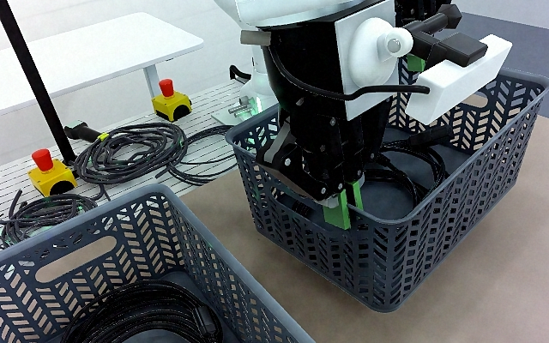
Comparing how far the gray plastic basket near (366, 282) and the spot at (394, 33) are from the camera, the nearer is the spot at (394, 33).
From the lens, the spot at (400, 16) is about 53cm away.
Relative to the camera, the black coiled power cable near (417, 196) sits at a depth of 53cm.
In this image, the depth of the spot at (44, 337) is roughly 49cm.
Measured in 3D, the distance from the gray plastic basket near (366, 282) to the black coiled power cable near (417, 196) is 13cm.
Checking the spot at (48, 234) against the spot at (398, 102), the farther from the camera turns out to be the spot at (398, 102).
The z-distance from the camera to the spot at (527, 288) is 49cm.
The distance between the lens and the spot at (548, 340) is 44cm.
